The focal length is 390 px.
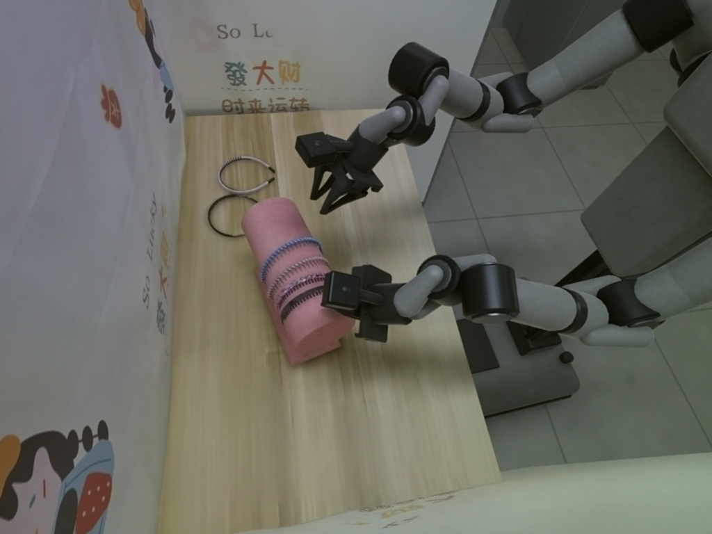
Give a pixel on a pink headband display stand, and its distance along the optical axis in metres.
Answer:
[303,336], 0.625 metres

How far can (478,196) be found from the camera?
2.021 m

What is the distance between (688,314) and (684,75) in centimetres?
161.9

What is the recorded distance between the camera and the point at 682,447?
149.7 centimetres

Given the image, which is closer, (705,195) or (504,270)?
(504,270)

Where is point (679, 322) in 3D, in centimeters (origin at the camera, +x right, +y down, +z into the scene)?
(144.6, 25.0, 175.7)

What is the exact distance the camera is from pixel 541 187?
2.087 metres

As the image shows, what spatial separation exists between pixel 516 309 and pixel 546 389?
111.9cm

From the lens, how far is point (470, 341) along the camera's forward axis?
143.0cm

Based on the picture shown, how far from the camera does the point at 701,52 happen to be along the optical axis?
598mm

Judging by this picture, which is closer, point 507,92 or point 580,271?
point 507,92

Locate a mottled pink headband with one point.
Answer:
(299, 280)

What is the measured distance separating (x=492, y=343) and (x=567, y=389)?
294 millimetres

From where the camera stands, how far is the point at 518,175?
6.938 feet

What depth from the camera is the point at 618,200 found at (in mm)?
776

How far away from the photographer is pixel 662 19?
1.820 ft

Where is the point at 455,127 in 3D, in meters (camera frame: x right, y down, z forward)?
(0.569, -0.800, 2.257)

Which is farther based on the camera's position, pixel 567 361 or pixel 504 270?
pixel 567 361

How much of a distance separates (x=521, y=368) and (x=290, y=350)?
0.962 metres
